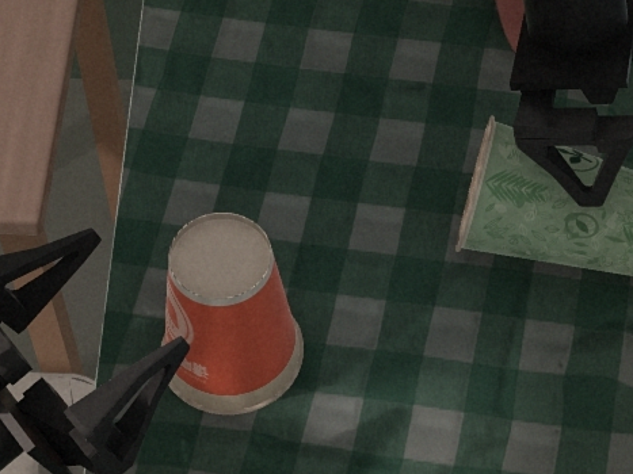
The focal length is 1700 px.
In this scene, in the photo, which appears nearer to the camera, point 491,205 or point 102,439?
point 102,439

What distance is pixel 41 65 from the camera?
4.766ft

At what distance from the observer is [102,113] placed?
1.83 m

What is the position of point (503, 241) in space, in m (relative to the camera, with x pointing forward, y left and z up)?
(1.053, -0.116, -0.003)

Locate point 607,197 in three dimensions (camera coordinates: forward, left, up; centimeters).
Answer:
(104.1, -17.9, 2.5)

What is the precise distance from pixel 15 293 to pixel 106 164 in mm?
936

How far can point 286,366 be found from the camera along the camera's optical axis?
104.1 cm

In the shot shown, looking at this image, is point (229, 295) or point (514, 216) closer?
point (229, 295)

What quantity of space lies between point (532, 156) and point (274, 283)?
16.5cm

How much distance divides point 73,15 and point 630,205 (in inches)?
24.57

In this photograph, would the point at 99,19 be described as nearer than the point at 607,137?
No

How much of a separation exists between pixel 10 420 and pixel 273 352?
0.598ft

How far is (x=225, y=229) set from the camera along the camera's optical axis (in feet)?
3.24

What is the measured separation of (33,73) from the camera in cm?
144.8

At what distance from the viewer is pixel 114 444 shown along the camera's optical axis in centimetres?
92.5

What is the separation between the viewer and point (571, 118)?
0.95 metres

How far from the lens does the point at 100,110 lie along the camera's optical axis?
1831mm

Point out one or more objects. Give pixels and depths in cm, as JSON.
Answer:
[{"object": "orange paper cup", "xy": [243, 336], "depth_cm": 98.6}]
